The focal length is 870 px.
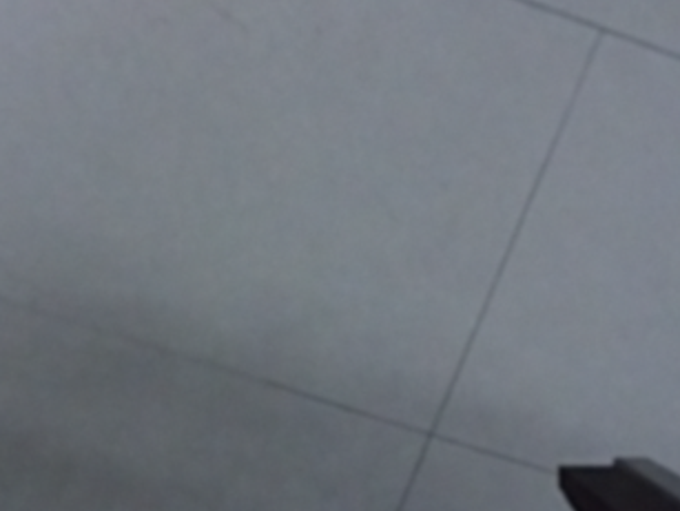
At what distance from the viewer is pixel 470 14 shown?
17.9 cm

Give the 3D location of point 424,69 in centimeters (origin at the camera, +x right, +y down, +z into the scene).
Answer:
(1.6, -3.8, 18.0)

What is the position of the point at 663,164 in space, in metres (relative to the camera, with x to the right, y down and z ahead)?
(0.065, -0.020, 0.198)

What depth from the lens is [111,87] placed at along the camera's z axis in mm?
166

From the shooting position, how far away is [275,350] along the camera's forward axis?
0.189m

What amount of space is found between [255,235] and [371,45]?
4.5cm

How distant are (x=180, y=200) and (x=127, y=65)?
0.030m

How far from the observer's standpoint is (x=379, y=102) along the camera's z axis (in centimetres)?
18.0

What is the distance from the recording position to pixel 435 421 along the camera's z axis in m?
0.203

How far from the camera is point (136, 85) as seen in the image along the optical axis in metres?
0.167

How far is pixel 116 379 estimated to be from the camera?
18.3cm

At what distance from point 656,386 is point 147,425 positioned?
11.1 cm

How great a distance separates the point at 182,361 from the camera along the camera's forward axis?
185 mm

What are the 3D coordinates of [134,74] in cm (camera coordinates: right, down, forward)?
(-4.1, -3.6, 16.6)

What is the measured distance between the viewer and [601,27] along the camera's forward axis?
0.187 metres
